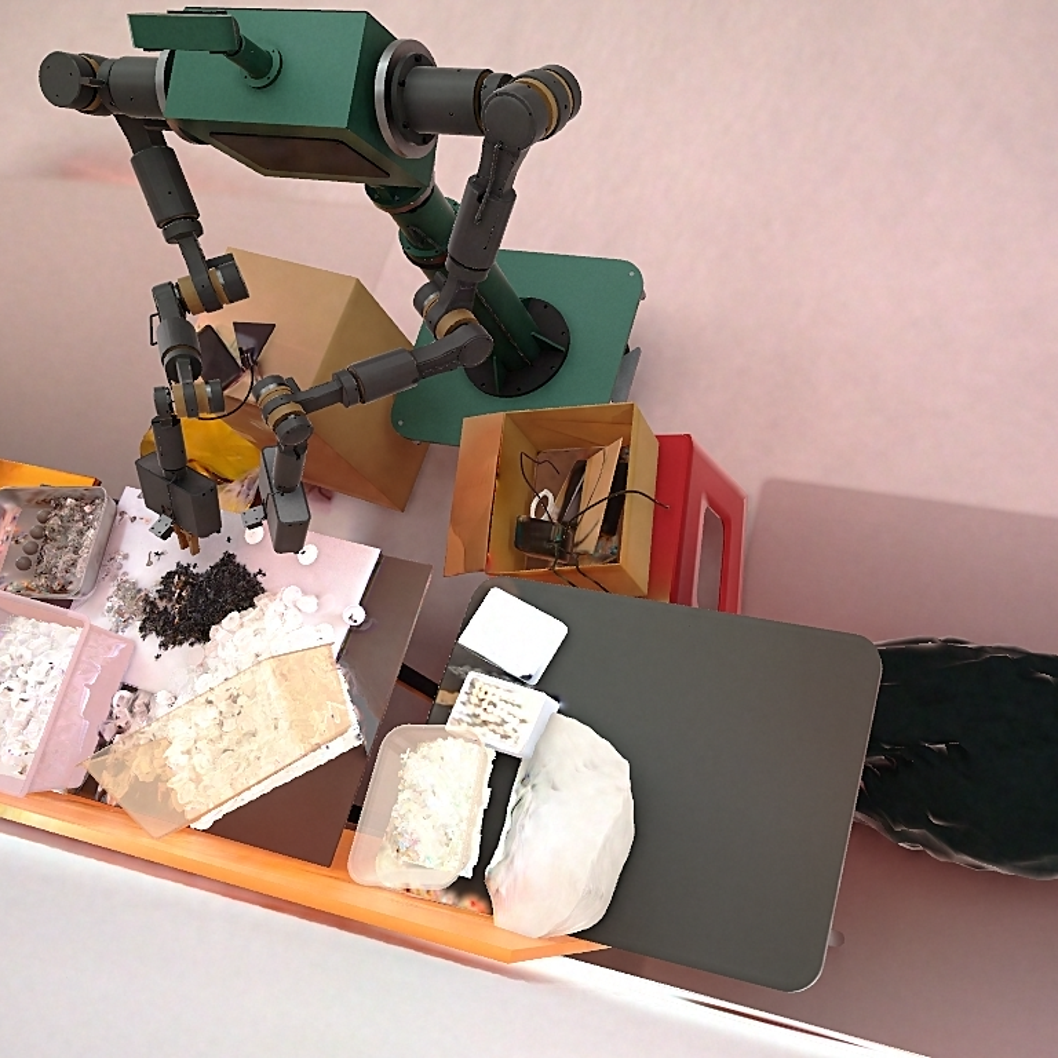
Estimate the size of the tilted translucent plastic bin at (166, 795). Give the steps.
Actual size ≈ 34.6 cm
Opposite edges: (117, 803), (340, 678)
Size in the image = √((340 - 117)² + (803 - 678)²) = 256 px
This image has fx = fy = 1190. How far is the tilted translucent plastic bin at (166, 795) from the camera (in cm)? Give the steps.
Depth = focal length · actual size / size in the image = 1190 · 34.6 / 256 = 160.8 cm
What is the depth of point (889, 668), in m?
2.162
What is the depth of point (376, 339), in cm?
258.6
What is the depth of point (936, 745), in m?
2.063
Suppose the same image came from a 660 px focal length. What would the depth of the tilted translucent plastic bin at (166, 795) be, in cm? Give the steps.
Depth = focal length · actual size / size in the image = 660 · 34.6 / 256 = 89.2 cm
